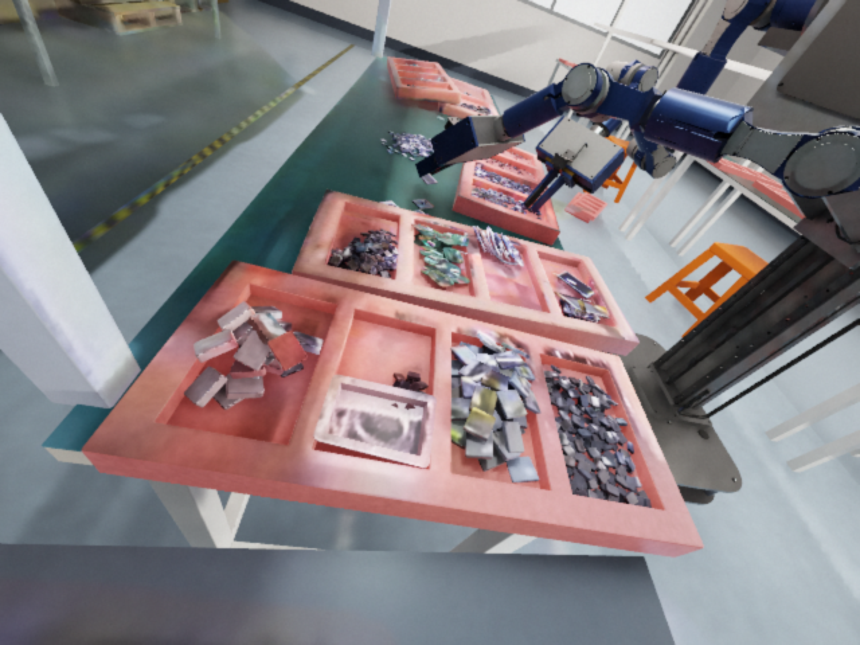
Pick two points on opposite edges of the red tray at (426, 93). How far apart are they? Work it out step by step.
Real size ≈ 22.4 cm
Edges: (389, 77), (454, 83)
Size in pixels = √((454 − 389)² + (83 − 77)²) = 65 px
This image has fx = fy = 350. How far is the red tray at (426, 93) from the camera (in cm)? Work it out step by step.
Depth = focal length × real size ÷ size in pixels = 350 × 22.4 ÷ 65 = 120.6 cm
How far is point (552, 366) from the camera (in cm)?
42.5
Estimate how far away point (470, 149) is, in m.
0.544
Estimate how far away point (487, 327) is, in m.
0.433
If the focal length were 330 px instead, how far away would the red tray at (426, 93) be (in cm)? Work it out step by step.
Depth = focal length × real size ÷ size in pixels = 330 × 22.4 ÷ 65 = 113.7 cm
